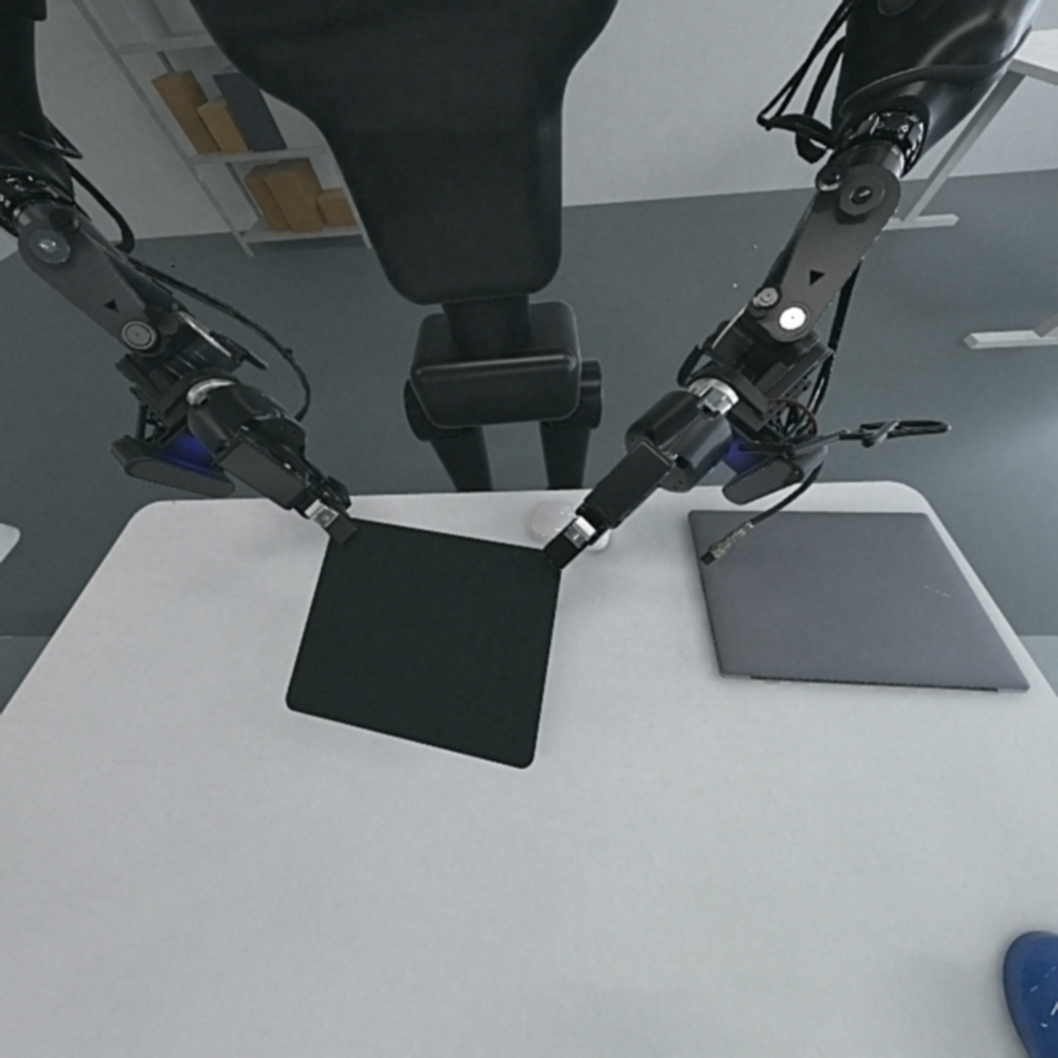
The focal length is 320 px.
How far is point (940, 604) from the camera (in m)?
0.36
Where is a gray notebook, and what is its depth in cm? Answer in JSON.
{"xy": [903, 613], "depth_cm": 36.3}
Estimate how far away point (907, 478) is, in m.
1.31
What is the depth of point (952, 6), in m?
0.21
